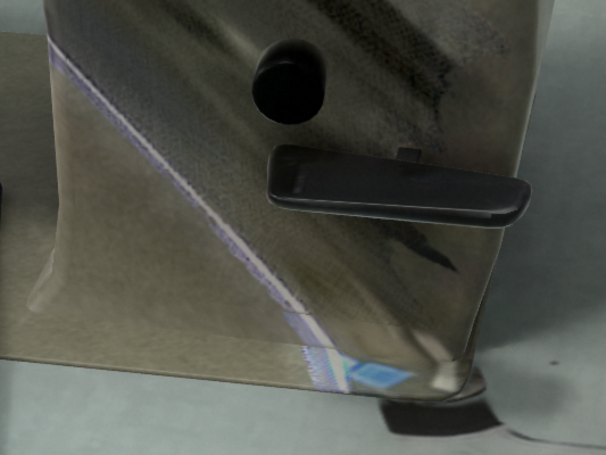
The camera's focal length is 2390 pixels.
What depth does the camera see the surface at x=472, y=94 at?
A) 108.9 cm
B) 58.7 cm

B)

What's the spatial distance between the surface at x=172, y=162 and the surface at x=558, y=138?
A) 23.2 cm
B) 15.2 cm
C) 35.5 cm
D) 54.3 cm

B)

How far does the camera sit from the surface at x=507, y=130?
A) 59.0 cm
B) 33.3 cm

A)

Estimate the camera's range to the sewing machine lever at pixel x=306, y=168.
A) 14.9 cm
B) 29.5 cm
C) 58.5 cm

C)

